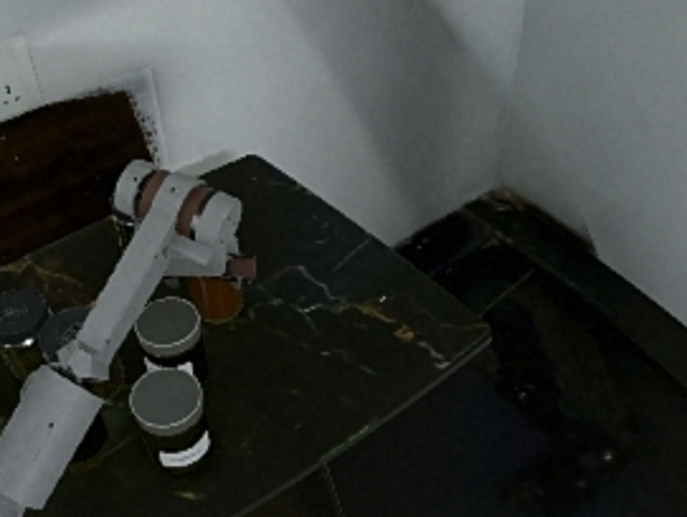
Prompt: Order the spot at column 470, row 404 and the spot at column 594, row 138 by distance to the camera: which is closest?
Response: The spot at column 470, row 404

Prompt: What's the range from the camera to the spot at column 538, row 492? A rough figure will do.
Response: 1.4 m

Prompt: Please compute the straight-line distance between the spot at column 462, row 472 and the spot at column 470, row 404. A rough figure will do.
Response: 0.2 m

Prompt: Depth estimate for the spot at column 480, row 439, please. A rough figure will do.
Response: 1.5 m

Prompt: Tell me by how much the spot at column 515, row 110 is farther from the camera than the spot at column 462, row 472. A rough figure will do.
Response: 0.7 m

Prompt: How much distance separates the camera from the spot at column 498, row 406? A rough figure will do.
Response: 1.6 m

